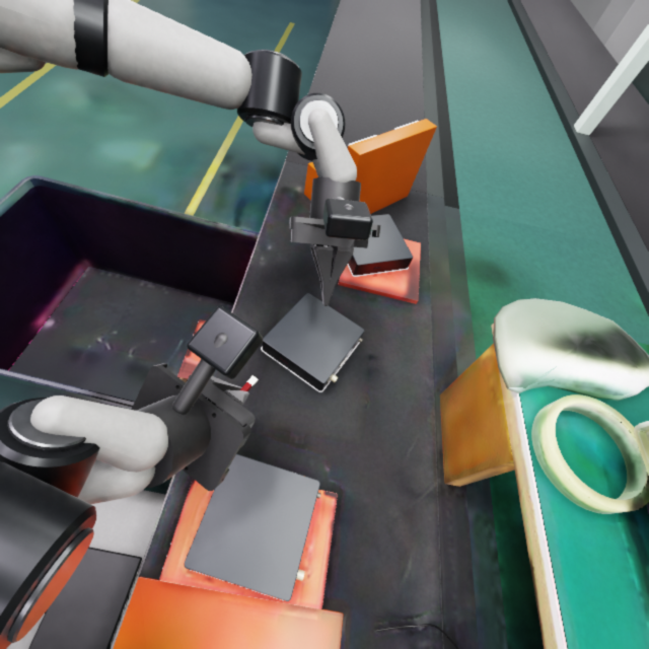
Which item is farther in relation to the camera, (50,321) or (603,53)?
(603,53)

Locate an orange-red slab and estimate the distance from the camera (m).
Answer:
(388,282), 0.599 m

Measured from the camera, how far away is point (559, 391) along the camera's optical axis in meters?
0.348

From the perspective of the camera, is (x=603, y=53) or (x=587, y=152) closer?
(x=587, y=152)

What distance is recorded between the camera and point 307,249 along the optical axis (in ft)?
2.045

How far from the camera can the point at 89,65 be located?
307 millimetres

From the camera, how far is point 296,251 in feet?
2.023

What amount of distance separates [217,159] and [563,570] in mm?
2146

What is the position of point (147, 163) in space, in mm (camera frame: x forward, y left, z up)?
(1854, 908, 824)

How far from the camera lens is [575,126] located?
3.462 feet

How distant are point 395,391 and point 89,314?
31.67 inches

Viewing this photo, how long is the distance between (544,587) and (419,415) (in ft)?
0.780

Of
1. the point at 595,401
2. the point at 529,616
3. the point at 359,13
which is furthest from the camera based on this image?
the point at 359,13

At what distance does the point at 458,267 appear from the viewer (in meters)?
0.688

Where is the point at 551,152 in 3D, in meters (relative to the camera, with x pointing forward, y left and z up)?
(0.993, -0.623, 0.472)

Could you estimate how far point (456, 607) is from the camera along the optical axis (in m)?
0.381

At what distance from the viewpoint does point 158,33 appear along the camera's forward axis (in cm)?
30.9

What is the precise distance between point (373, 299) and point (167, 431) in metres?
0.400
